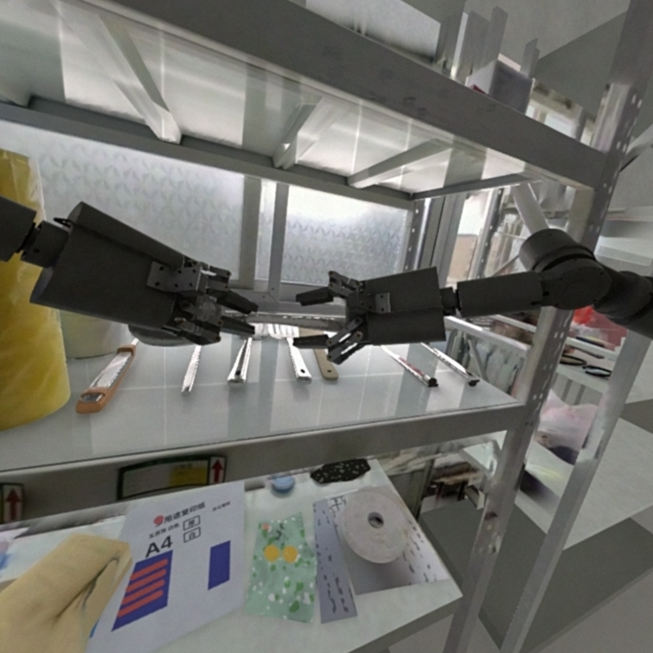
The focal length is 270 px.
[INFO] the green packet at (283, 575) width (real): 14 centimetres.
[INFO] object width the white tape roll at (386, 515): 17 centimetres.
